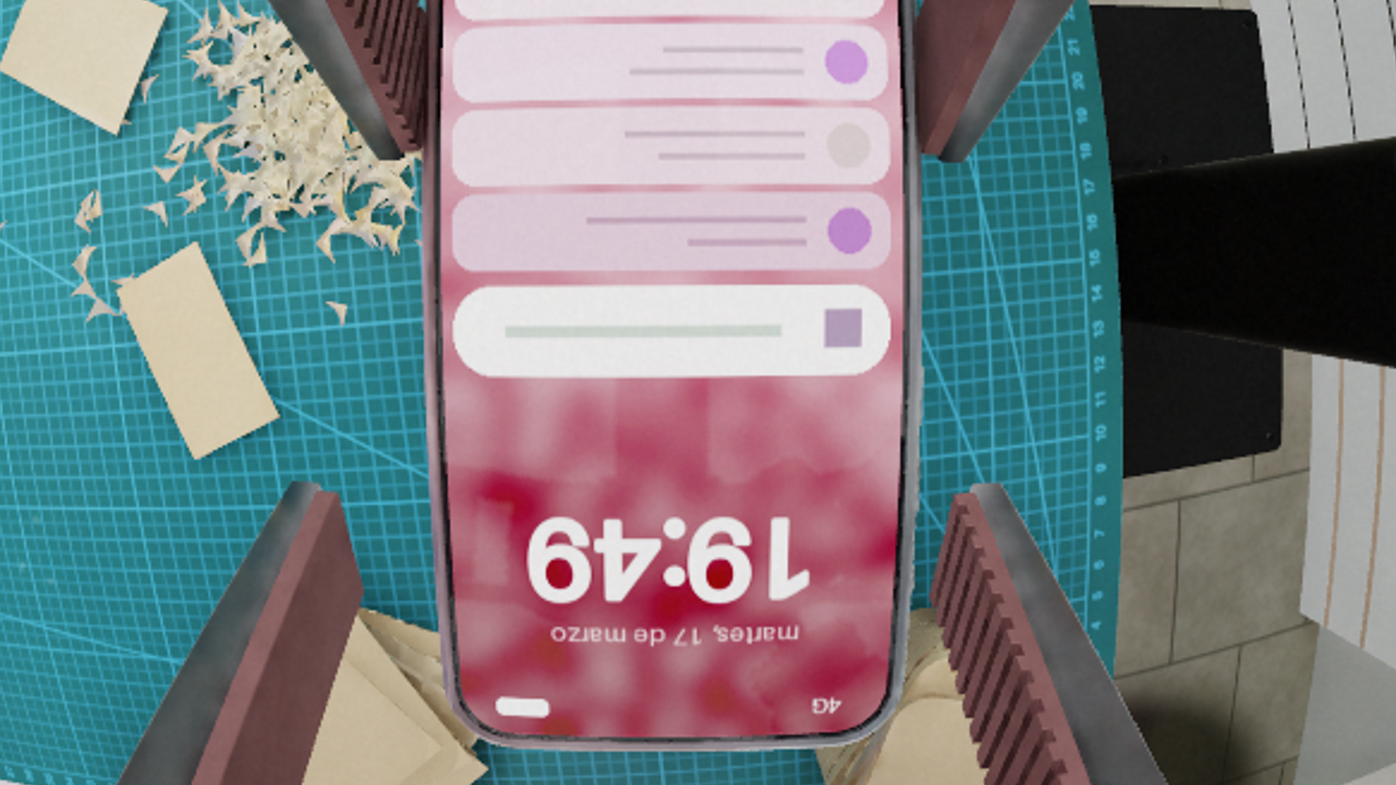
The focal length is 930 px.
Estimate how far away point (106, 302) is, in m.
0.24
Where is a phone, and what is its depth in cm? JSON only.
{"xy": [733, 499], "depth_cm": 13.4}
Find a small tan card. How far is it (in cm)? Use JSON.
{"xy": [94, 44], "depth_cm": 24.0}
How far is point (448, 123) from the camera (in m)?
0.13
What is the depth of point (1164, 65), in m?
0.99
